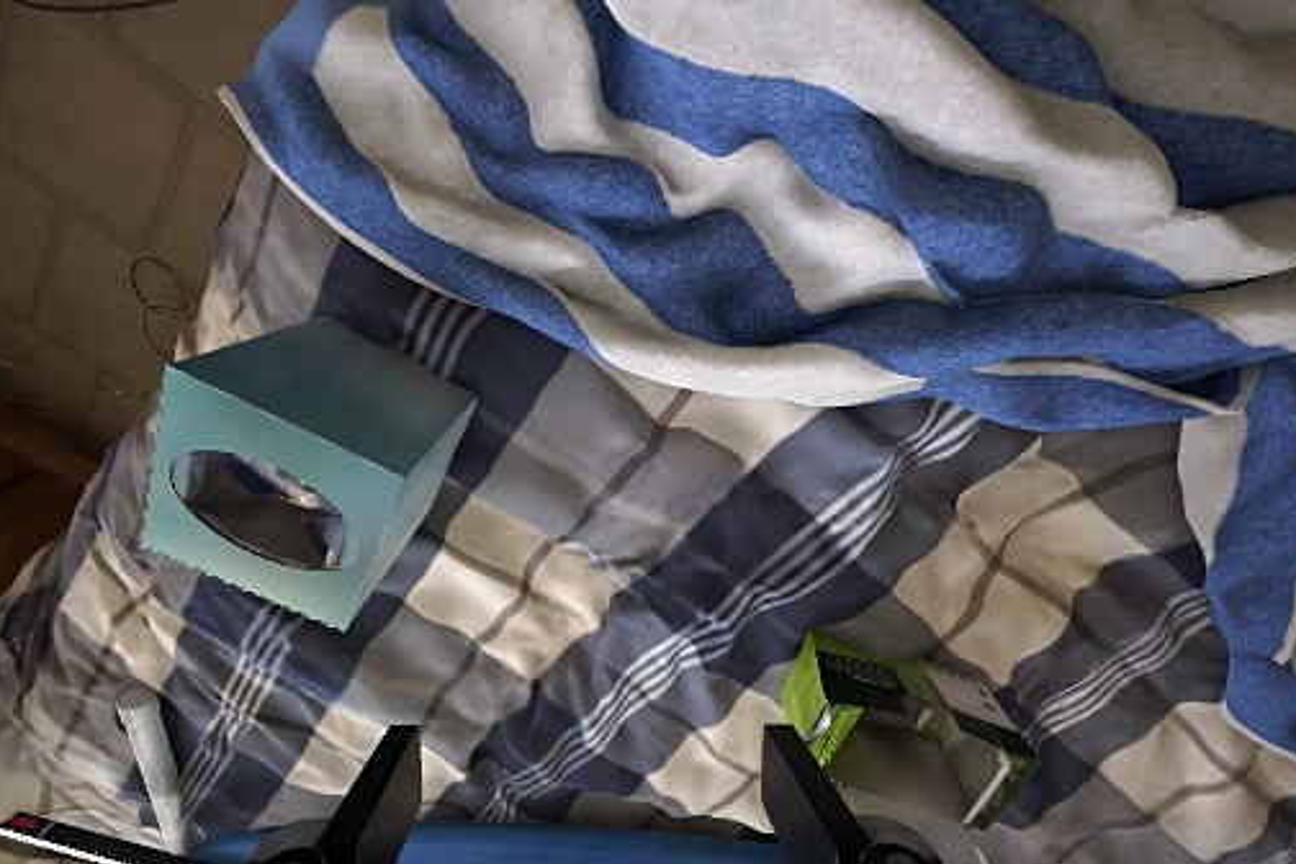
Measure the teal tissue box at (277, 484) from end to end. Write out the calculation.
Actual size ≈ 16.5 cm
Edge pixels: (235, 585), (346, 324)
Size in pixels = √((346 − 235)² + (585 − 324)²) = 284 px
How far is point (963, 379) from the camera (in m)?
0.290
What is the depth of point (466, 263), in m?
0.289
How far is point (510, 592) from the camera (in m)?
0.438
